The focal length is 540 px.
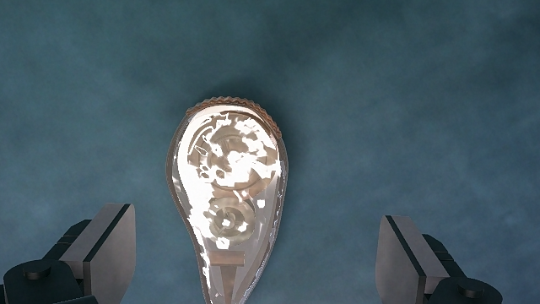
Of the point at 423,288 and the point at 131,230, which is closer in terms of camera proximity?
the point at 423,288

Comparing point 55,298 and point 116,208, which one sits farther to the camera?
point 116,208

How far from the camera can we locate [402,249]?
12.7cm

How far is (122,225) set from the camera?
0.136 m

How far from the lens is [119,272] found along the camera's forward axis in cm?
13.5

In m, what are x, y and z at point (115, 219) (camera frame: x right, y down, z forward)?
(-0.038, 0.017, 0.133)

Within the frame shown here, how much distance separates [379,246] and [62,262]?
8.3 centimetres

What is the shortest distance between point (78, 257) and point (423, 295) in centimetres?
7.3

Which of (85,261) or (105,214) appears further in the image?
(105,214)

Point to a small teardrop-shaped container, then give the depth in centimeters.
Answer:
(229, 159), 19.1 centimeters

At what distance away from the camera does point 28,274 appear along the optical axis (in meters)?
0.102

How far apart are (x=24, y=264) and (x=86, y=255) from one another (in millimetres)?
12

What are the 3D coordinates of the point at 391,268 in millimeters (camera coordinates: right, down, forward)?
(31, 29, 135)

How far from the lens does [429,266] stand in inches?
4.61

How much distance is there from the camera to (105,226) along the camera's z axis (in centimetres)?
12.9

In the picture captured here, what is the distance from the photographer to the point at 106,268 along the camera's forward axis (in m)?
0.124

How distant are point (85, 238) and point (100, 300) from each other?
0.014 metres

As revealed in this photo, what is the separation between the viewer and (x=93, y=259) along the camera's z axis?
0.114 meters
